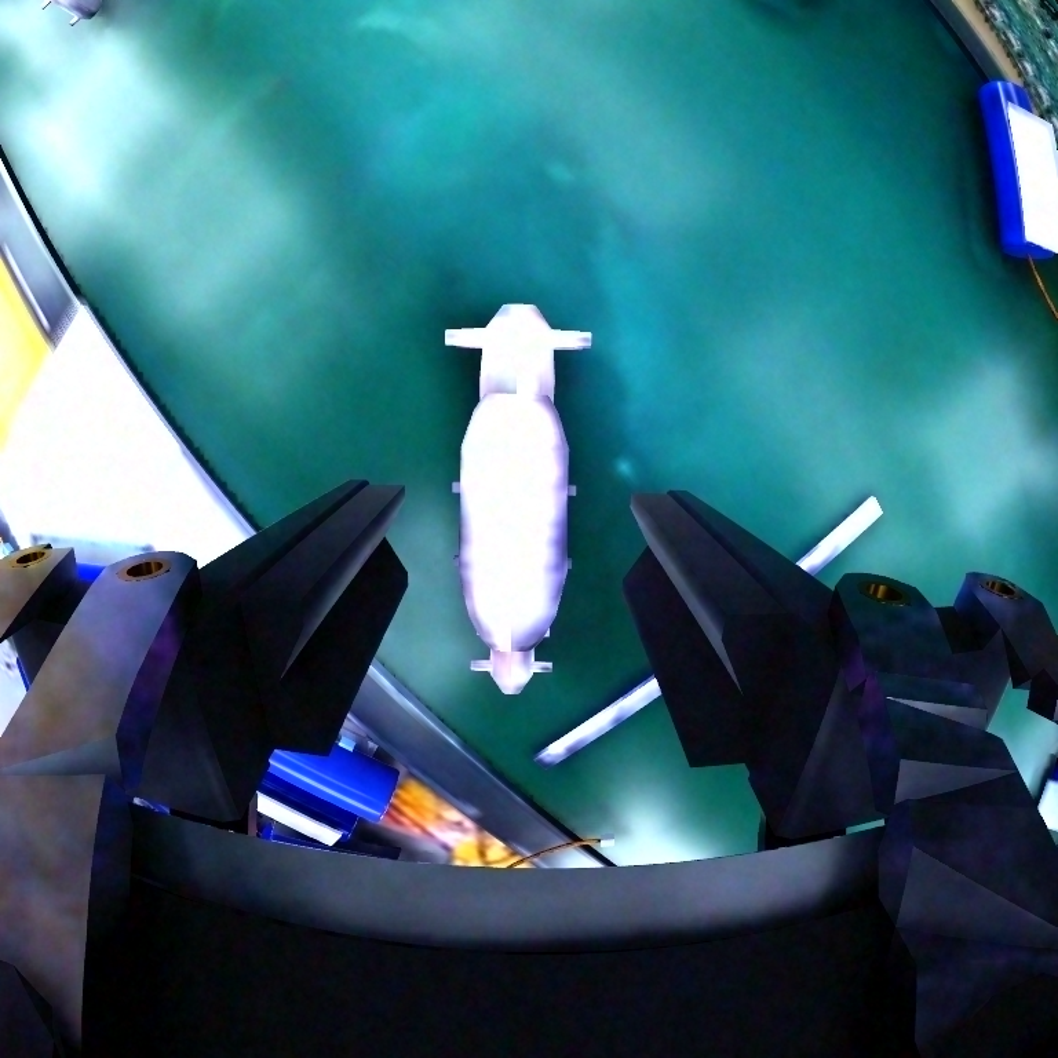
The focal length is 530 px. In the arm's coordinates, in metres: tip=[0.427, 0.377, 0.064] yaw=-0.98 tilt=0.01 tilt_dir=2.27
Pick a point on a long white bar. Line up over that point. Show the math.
Long white bar: at (623, 711)
Going straight down, the gripper lands at: (516, 531)
Gap right in the picture ~ 0.034 m
Gap up in the picture ~ -0.069 m
Picture right, in the arm's axes = (cos(yaw), sin(yaw)) = (cos(-0.98), sin(-0.98)) = (0.557, -0.830)
Picture up, in the arm's axes = (-sin(yaw), cos(yaw)) = (0.830, 0.557)
Move = gap right * picture right + gap up * picture up = 0.034 * (0.557, -0.830) + (-0.069) * (0.830, 0.557) = (-0.038, -0.067) m
Goal = tip + move = (0.427, 0.377) + (-0.038, -0.067) = (0.389, 0.310) m
Length of the move = sqrt((-0.038)**2 + (-0.067)**2) = 0.077 m
Lined up before the move (within 0.02 m)? 0.077 >= 0.02, so no
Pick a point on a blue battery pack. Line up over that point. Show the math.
Blue battery pack: at (1028, 196)
Going straight down, the gripper lands at: (516, 531)
Gap right in the picture ~ 0.157 m
Gap up in the picture ~ 0.112 m
Picture right, in the arm's axes = (cos(yaw), sin(yaw)) = (cos(-0.98), sin(-0.98)) = (0.557, -0.830)
Picture up, in the arm's axes = (-sin(yaw), cos(yaw)) = (0.830, 0.557)
Move = gap right * picture right + gap up * picture up = 0.157 * (0.557, -0.830) + 0.112 * (0.830, 0.557) = (0.180, -0.068) m
Goal = tip + move = (0.427, 0.377) + (0.180, -0.068) = (0.607, 0.309) m
Length of the move = sqrt(0.180**2 + (-0.068)**2) = 0.192 m
Lined up before the move (within 0.02 m)? 0.192 >= 0.02, so no
